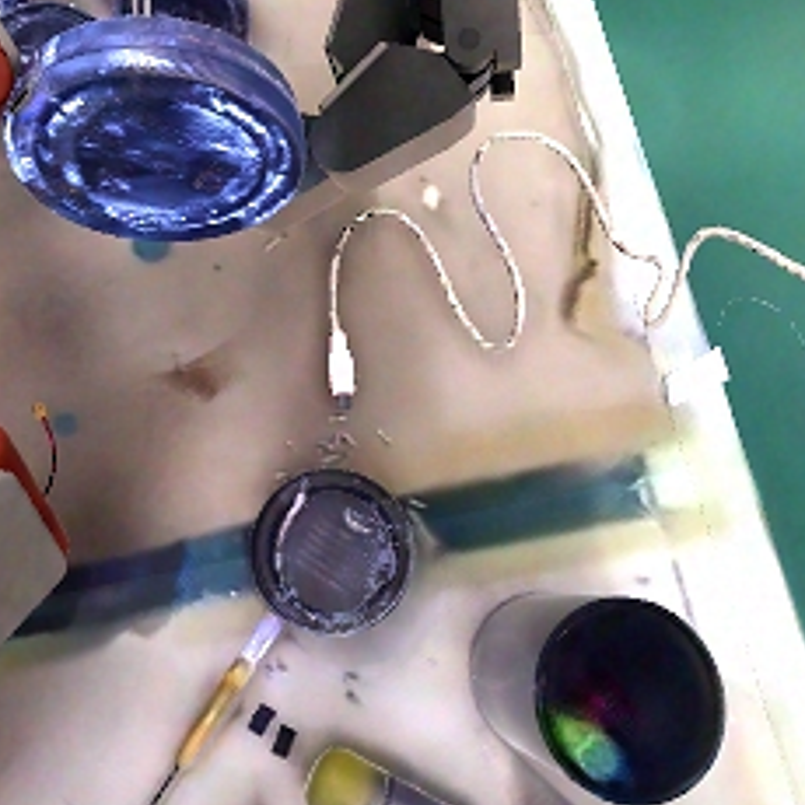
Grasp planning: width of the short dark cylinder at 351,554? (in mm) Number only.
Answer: 63
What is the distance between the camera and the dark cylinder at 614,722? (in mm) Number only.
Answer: 265
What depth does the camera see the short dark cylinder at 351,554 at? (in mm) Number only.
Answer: 312
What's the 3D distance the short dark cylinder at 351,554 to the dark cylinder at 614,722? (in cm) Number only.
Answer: 10.6
